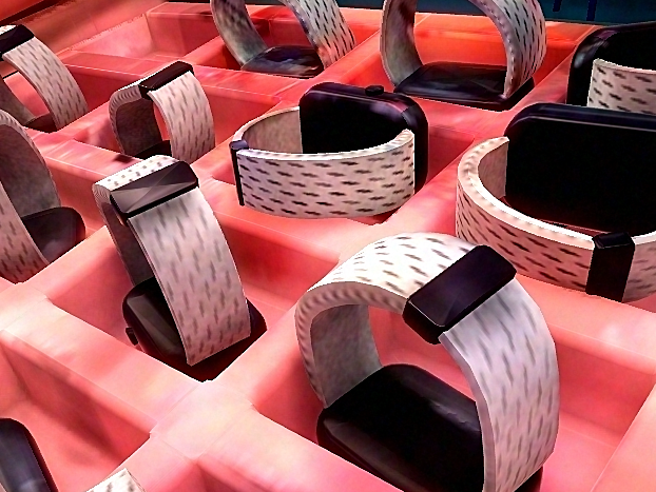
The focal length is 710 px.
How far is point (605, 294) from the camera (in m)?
0.175
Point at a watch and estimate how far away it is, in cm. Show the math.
Position in the image: (526, 47)
Endpoints: (381, 11), (547, 41)
Size in the image = sqrt((547 - 381)^2 + (41 - 11)^2) = 169 px
True size ≈ 6.4 cm
Distance = focal length * true size / size in the image = 710 * 6.4 / 169 = 26.9 cm
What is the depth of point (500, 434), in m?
0.130
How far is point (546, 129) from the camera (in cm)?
19.9
